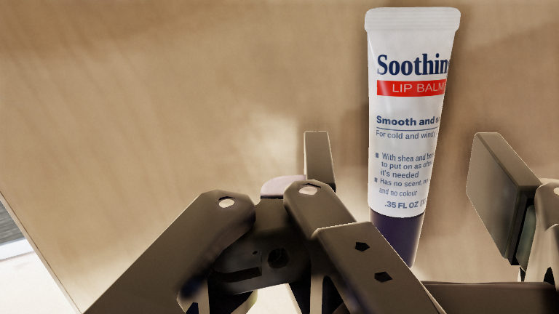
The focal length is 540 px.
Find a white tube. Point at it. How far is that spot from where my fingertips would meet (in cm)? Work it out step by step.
Where the fingertips would meet: at (396, 159), depth: about 17.1 cm
White tube: at (393, 51), depth: about 15.7 cm
Ahead = object depth - fingertip depth = 15.7 - 17.1 = -1.4 cm
Right of the fingertips: about -0.4 cm
Down from the fingertips: about -3.2 cm
Total distance = sqrt(ahead^2 + right^2 + down^2) = sqrt((-1.4)^2 + (-0.4)^2 + (-3.2)^2) = 3.5 cm
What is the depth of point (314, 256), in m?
0.104
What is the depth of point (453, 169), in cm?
18.0
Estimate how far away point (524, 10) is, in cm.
15.7
